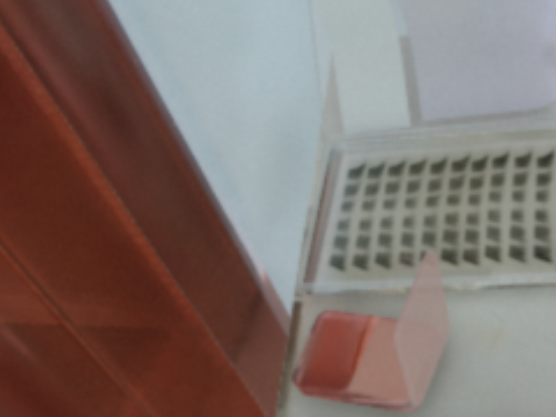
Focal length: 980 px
Prompt: Which is nearest the camera out of the spot at (337, 198) and the pink blush compact located at (369, 353)? Reply in plain English.
Response: It's the pink blush compact located at (369, 353).

Prompt: closer one? the spot at (404, 408) / the spot at (547, 154)
Reply in plain English.
Response: The spot at (404, 408).

Prompt: How far is the clear false lash tray located at (378, 26) from me, looking through this camera? Reply in plain English.
Response: Looks like 51.9 cm.

Prompt: Give an estimate of the distance between the spot at (355, 320) and the clear false lash tray located at (378, 26). Reply in plain English.
Response: The distance is about 15.9 cm.

Prompt: Report the depth value at the spot at (513, 249). Reply in plain English.
Response: Depth: 46.4 cm.

